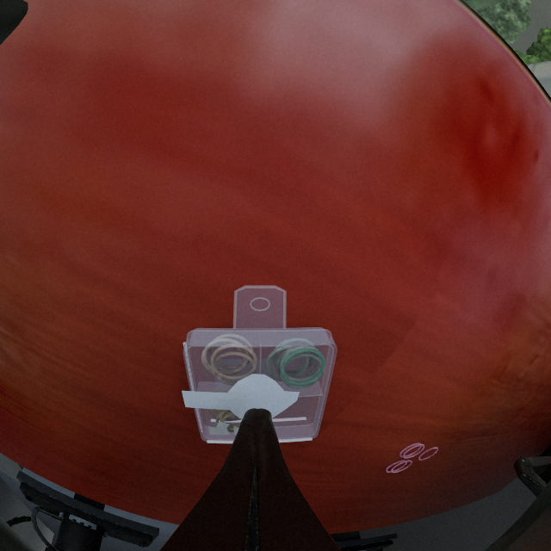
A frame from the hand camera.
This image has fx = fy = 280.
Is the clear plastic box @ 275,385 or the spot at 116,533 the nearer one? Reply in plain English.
Between the clear plastic box @ 275,385 and the spot at 116,533, the lens is nearest to the clear plastic box @ 275,385.

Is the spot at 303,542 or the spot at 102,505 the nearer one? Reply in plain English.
Between the spot at 303,542 and the spot at 102,505, the lens is nearest to the spot at 303,542.

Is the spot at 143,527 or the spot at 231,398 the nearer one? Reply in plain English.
Between the spot at 143,527 and the spot at 231,398, the lens is nearest to the spot at 231,398.

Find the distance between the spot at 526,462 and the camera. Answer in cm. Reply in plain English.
The depth at the spot at 526,462 is 9 centimeters.

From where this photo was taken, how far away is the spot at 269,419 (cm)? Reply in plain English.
The spot at 269,419 sits 8 centimeters from the camera.

